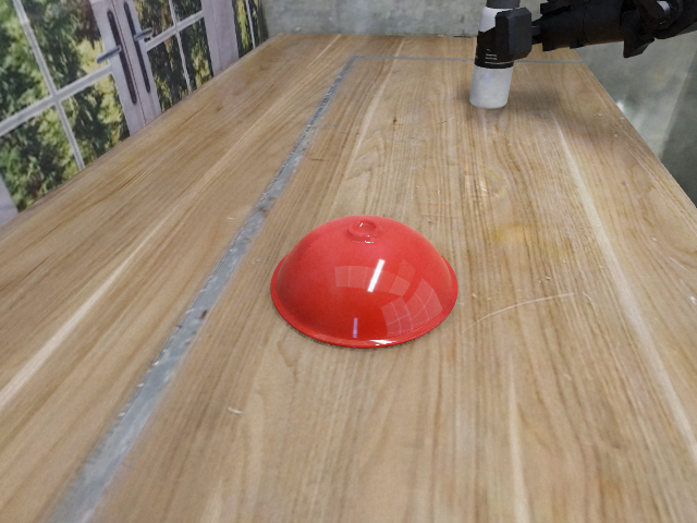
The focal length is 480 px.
[request] Checking: how far is the red bowl near x=343, y=302 from my camera right now? A rough figure will do.
[reply] It's roughly 37 centimetres from the lens.
[request] Please tell me the depth of the spot at pixel x=319, y=150 as seen from the camera. A rough figure will do.
[reply] 66 centimetres or so.
[request] For this image, is the camera closer to the spot at pixel x=387, y=298 or not, when compared with the spot at pixel x=70, y=125?
[reply] Yes.
[request] I need to know which is nearer the camera, the spot at pixel x=547, y=444 or the spot at pixel x=543, y=36.
[reply] It looks like the spot at pixel x=547, y=444 is nearer.
[request] Looking at this photo, is the spot at pixel x=405, y=498 or the spot at pixel x=427, y=186 farther from where the picture was taken?
[reply] My answer is the spot at pixel x=427, y=186.
